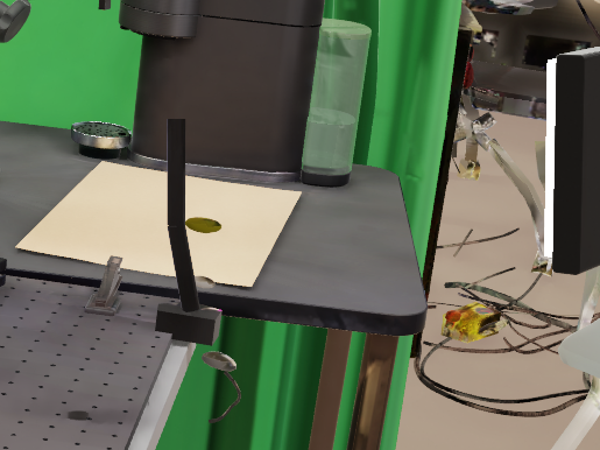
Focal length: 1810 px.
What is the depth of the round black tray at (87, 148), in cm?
266.7
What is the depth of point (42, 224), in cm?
230.5
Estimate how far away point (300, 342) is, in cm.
298.5
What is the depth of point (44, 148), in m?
2.676
